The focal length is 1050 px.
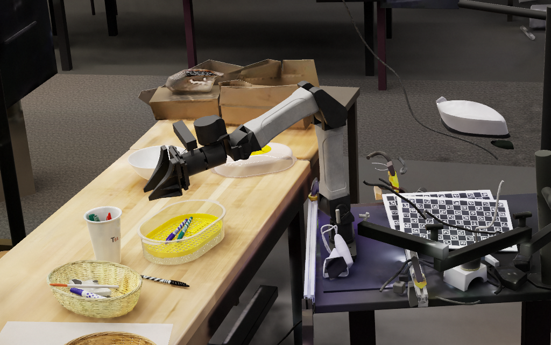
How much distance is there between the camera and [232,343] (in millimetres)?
3776

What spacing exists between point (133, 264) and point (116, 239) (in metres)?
0.082

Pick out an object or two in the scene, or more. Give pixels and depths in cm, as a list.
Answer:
- pale yellow wicker basket (96, 310): 230.8 cm

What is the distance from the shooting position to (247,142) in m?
2.556

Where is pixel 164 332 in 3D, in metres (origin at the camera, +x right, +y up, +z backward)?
(-0.239, -0.344, -2.264)

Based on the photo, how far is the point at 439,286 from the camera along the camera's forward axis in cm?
261.2

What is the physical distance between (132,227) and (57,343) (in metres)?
0.570

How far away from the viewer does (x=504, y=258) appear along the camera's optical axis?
2720mm

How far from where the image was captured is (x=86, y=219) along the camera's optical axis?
2510 mm

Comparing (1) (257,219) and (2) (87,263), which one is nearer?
(2) (87,263)

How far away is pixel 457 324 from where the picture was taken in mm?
4002

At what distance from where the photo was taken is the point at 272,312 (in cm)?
415.7

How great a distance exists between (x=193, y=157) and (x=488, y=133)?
705 millimetres

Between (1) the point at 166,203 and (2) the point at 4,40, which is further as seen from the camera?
(2) the point at 4,40

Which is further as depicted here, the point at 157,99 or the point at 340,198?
the point at 157,99

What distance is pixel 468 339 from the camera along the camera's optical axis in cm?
389.7

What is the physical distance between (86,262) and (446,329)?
1.898 metres

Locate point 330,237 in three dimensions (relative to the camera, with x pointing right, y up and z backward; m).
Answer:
(0.147, -0.173, -2.816)
